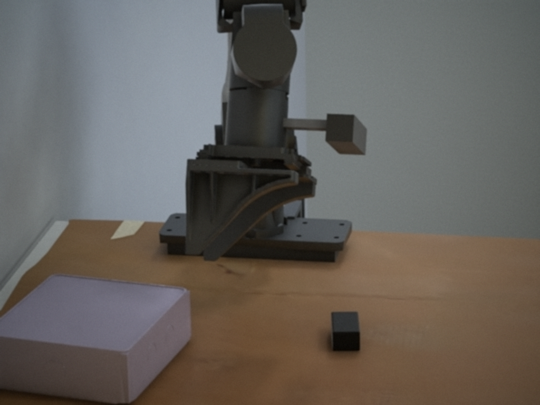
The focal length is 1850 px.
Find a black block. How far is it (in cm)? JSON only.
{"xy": [344, 325], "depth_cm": 173.0}
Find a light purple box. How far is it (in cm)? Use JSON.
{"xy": [128, 340], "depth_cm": 162.7}
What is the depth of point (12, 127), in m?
1.93
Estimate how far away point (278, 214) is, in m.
1.95
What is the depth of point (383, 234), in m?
2.02
